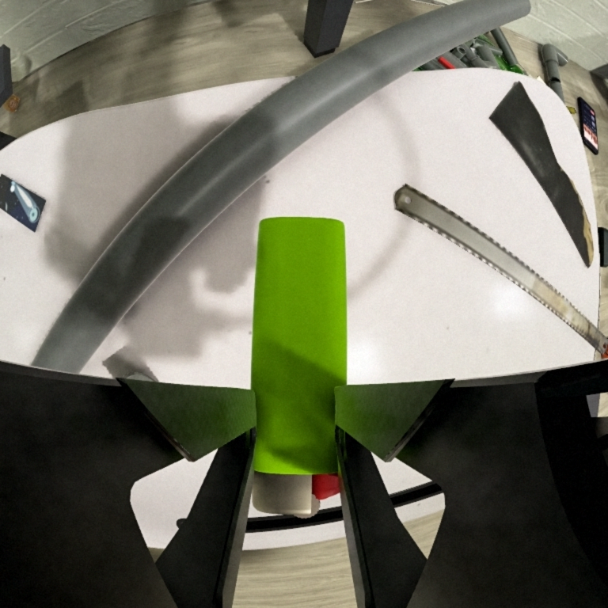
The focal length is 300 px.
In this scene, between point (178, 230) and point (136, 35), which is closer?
point (178, 230)

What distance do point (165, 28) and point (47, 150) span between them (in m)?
0.436

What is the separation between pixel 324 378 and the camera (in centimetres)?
6.8

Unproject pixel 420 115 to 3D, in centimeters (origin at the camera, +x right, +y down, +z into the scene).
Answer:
(7.7, -12.5, 16.1)

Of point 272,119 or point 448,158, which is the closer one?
point 272,119

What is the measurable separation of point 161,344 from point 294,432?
13.7cm

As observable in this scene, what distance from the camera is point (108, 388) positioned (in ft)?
0.063

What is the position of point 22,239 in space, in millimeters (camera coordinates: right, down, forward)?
(-210, -48, 150)

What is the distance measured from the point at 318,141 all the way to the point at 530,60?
738mm

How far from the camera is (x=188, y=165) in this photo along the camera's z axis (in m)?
0.129

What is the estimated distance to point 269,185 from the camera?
16.2cm

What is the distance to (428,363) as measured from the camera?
188mm

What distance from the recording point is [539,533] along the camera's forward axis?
9 millimetres

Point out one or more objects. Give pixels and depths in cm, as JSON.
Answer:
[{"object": "green lighter", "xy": [290, 435], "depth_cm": 6.5}, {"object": "black irregular scrap", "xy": [521, 134], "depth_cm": 16.5}, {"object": "long grey pvc pipe", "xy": [409, 44], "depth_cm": 12.2}, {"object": "hacksaw blade", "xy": [476, 243], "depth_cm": 17.5}, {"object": "phone", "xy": [592, 137], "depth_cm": 41.3}]

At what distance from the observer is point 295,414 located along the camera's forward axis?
66 millimetres

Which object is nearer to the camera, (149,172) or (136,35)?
(149,172)

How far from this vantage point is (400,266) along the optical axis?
0.576 feet
